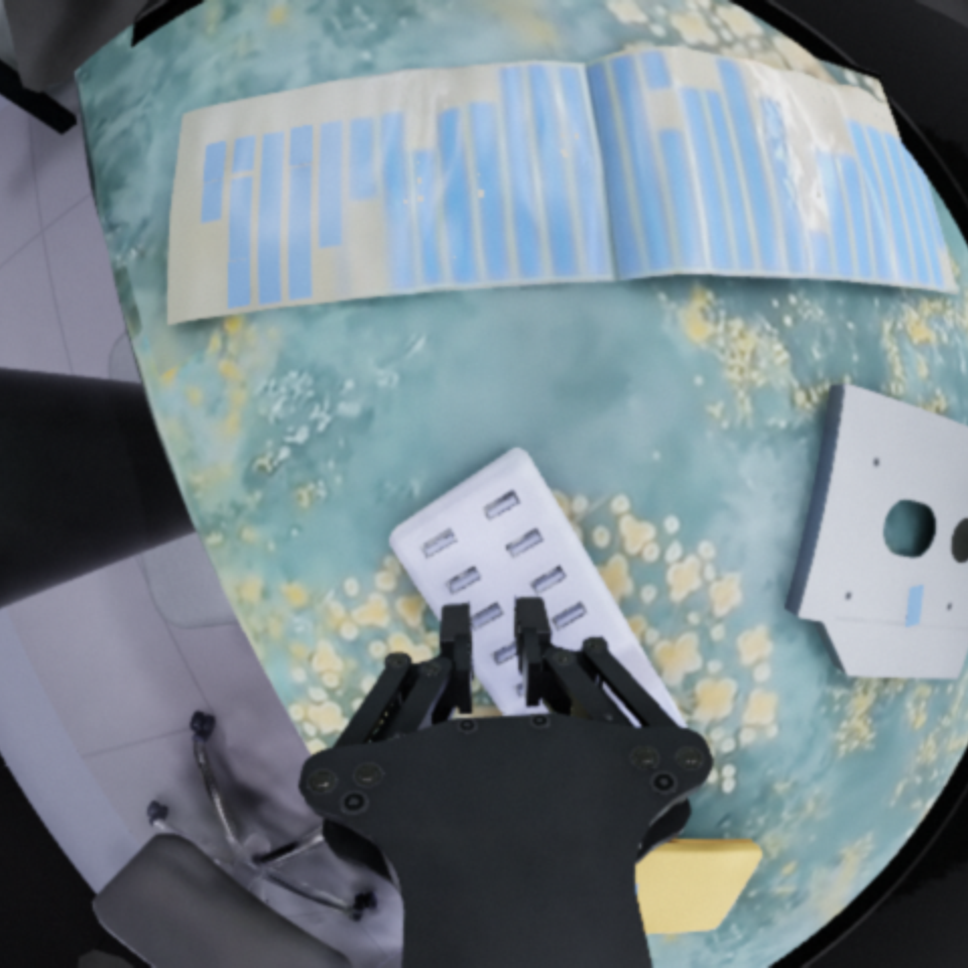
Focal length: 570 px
Lining the jaws up with the blue striped paper sheet at (545, 178) requires a translation of 2.6 centimetres right and 13.3 centimetres up.
I need to move sideways to line up with the spot at pixel (444, 325), and the move is 1.4 centimetres left.
The horizontal and vertical correction to target the spot at pixel (190, 166) is 12.6 centimetres left and 15.1 centimetres up.
Counting only the direction the gripper points, the blue striped paper sheet at (545, 178) is ahead of the jaw tips by 9.6 centimetres.
The gap from the gripper tips to the spot at pixel (489, 327) is around 10.6 centimetres.
